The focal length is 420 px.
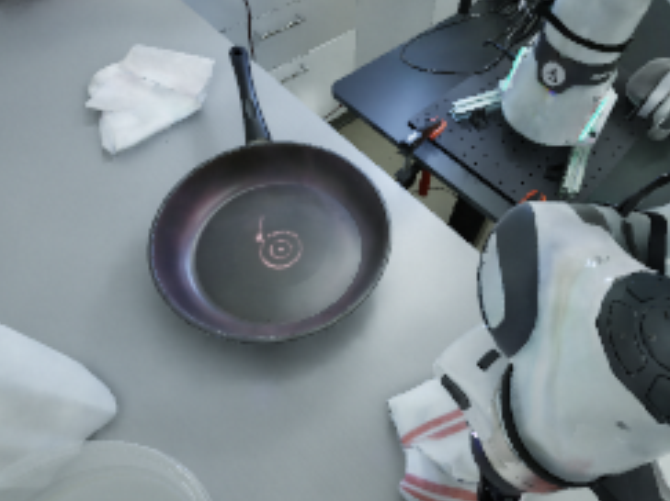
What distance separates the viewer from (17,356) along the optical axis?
41.7cm

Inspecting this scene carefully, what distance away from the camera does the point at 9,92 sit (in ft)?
2.634

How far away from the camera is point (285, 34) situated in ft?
4.486

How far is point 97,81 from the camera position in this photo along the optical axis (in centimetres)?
78.7

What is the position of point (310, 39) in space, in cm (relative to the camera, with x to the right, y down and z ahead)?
(-5.7, -72.1, 144.6)

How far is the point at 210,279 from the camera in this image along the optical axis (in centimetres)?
62.4

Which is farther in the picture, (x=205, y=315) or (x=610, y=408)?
(x=205, y=315)

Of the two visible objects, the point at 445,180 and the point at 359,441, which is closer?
the point at 359,441

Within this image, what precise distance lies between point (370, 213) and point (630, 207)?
0.437 m

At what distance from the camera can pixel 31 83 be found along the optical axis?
81.2 cm

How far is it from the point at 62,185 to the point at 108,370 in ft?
0.985

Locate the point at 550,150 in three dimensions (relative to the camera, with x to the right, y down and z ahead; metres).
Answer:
(0.373, -0.172, 0.651)

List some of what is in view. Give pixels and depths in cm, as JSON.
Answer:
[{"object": "black frying pan", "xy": [224, 273], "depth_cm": 62.6}, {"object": "white folded towel", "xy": [153, 97], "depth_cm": 76.5}]

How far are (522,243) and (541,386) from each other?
8.8 centimetres

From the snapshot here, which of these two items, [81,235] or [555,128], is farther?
[81,235]

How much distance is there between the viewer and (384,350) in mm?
566

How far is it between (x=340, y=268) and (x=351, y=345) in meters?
0.112

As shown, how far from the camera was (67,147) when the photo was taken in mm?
745
